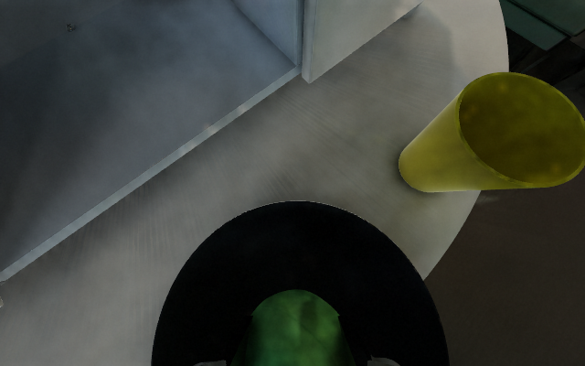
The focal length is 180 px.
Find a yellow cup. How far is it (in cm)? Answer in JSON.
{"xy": [517, 134], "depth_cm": 13.4}
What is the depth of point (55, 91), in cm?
13.0
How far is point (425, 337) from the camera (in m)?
0.111
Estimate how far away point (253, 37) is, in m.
0.138
